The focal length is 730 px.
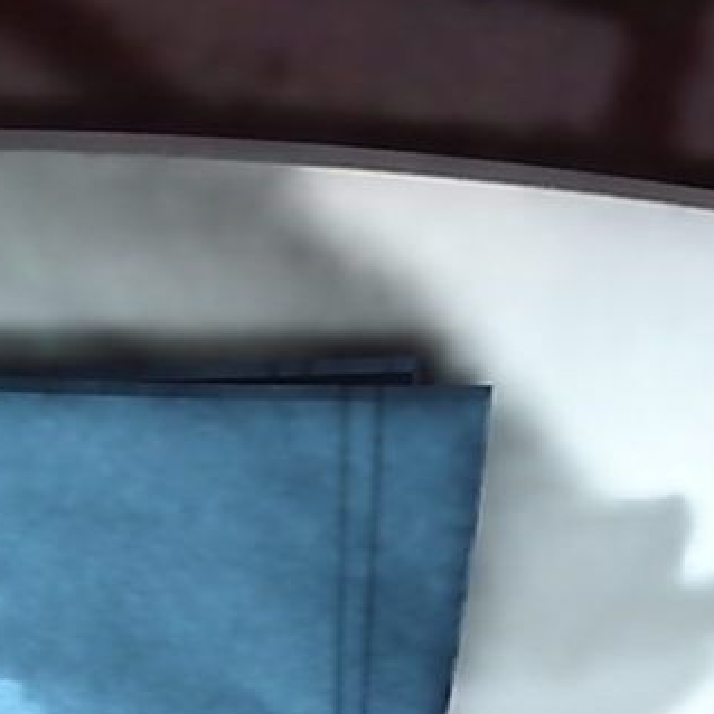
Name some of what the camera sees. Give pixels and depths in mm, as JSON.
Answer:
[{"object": "sleeveless shirt", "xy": [294, 574], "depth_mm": 100}]

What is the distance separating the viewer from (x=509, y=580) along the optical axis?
114 mm

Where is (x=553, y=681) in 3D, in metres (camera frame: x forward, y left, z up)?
(0.124, -0.037, -0.061)

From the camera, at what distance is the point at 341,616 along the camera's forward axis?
0.103m

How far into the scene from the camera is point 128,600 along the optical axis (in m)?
0.101

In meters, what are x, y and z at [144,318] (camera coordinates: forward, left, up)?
(0.094, 0.028, 0.005)

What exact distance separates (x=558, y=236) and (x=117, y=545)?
2.90 inches

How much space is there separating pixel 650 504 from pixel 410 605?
4.1cm

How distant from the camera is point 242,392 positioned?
3.54 inches

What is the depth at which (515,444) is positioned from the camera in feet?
0.340

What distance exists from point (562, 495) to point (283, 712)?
5.8 centimetres

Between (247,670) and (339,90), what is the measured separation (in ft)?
2.517

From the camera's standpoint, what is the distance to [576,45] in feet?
2.542

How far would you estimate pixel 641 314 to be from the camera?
96 mm

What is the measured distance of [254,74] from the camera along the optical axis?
30.64 inches
